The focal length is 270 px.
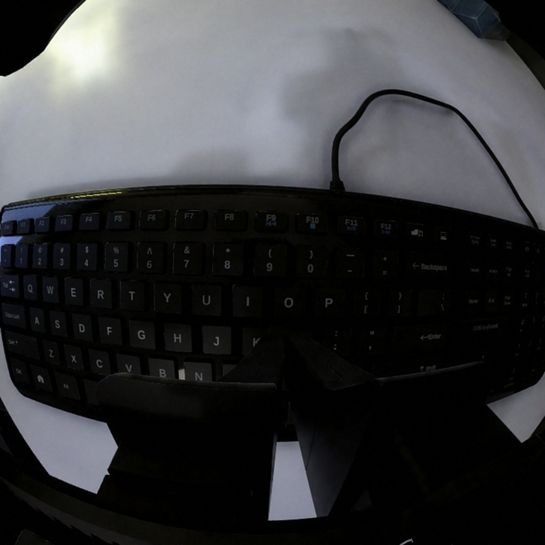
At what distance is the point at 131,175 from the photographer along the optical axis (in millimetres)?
142

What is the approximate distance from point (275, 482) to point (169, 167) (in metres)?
0.209

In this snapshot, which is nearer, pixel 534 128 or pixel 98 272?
pixel 98 272

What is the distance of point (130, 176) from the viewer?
0.142 metres

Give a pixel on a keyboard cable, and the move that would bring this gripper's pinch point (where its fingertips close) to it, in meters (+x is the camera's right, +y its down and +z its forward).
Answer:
(352, 122), offset (0.042, -0.112, 0.022)

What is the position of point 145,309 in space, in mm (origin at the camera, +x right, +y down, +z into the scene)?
(-61, 18, 117)

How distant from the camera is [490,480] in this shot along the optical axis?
0.018 metres

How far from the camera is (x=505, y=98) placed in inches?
6.76

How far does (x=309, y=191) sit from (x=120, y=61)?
7.93 inches

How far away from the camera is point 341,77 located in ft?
0.509

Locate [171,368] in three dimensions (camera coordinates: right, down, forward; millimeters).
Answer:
(-50, 47, 119)

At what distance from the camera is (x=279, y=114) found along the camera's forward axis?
150 mm

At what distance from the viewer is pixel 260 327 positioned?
12.0 cm

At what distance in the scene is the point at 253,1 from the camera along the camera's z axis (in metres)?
0.158

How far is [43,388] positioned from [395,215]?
23.5 cm

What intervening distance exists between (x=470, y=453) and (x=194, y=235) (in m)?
0.123

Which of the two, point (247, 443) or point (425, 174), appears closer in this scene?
point (247, 443)

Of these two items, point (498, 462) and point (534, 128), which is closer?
point (498, 462)
